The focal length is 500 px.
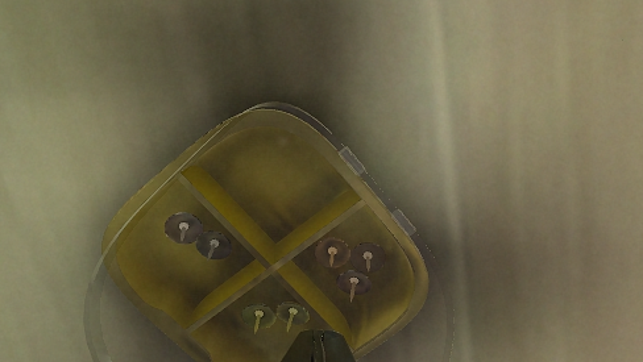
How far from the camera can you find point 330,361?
0.07 m

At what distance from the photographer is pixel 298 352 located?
7.3cm

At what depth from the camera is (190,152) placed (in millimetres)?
121

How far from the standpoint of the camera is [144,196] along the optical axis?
0.411ft

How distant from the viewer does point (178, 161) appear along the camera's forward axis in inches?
4.80

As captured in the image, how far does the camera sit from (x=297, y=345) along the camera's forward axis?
7.5 centimetres

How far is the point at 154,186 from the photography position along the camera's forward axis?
0.407 feet

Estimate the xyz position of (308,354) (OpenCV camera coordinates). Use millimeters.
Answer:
(-2, 25, 71)

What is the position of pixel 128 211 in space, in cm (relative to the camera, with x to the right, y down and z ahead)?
(-4.8, 0.8, 12.7)

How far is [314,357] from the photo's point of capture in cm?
7.1

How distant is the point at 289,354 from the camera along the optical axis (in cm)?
7.2
